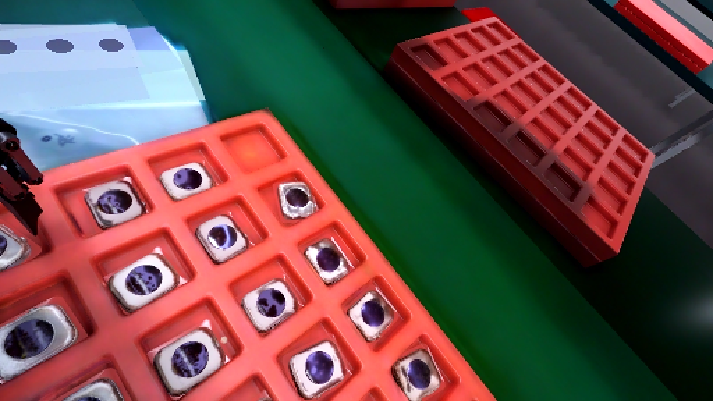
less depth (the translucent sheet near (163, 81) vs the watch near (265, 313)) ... the watch
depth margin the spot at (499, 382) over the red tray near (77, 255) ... 4.2 in
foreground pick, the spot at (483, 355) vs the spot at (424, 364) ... the spot at (424, 364)
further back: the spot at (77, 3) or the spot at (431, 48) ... the spot at (431, 48)
